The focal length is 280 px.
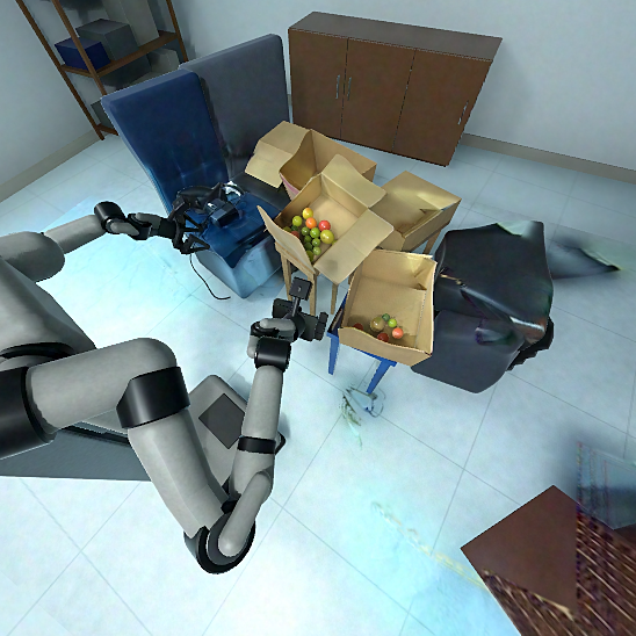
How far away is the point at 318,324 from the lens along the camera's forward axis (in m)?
0.650

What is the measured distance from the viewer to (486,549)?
1075mm

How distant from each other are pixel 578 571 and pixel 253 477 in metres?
1.514

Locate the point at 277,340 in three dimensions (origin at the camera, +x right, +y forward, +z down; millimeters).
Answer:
(-74, 503, 45)

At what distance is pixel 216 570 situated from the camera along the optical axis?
13.27 inches

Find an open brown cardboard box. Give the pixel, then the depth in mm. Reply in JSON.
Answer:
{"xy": [335, 188], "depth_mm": 1184}

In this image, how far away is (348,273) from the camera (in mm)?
1044

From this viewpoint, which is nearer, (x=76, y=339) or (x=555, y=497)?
(x=76, y=339)

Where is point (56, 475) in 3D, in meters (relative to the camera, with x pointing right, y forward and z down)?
(-0.524, 0.512, 0.317)

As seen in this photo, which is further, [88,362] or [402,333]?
[402,333]

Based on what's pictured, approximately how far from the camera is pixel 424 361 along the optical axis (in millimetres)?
1342

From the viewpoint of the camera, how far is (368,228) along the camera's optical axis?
3.557ft

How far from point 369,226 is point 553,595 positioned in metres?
1.583

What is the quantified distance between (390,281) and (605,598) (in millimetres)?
1474

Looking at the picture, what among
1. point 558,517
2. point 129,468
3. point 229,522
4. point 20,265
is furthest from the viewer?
point 558,517

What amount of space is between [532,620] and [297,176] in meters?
2.165

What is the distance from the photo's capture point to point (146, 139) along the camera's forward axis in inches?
49.06

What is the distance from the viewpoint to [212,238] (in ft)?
4.582
